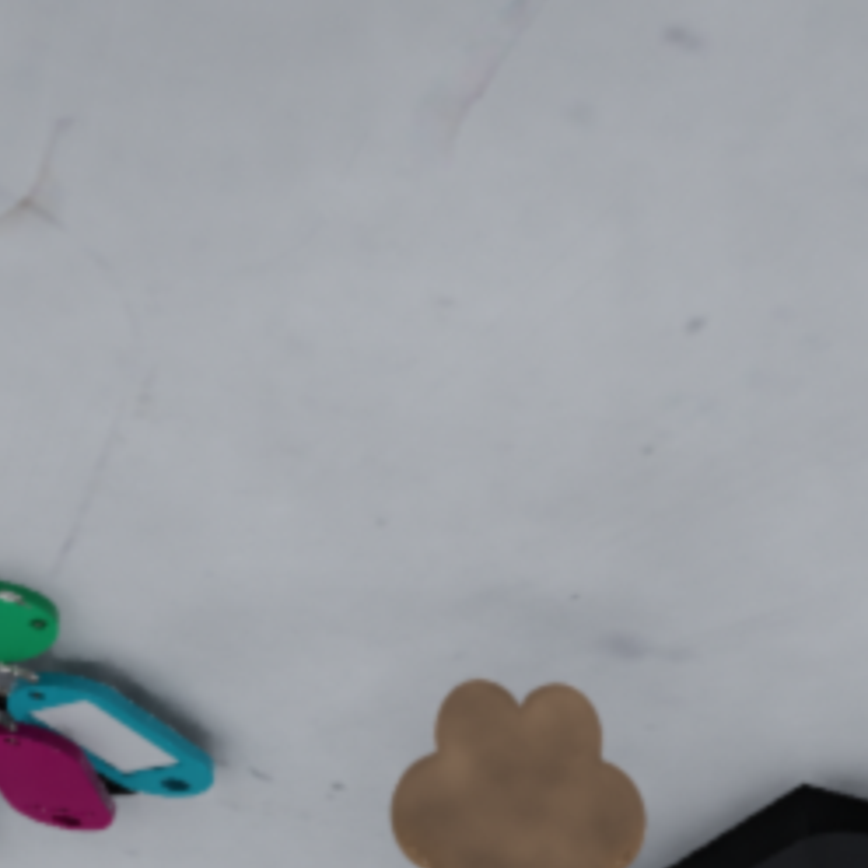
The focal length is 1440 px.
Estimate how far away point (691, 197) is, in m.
0.17
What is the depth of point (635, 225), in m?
0.18
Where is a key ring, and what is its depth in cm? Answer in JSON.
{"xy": [36, 729], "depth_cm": 26.8}
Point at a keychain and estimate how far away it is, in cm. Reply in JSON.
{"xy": [544, 803], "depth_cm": 21.5}
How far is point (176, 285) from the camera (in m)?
0.18
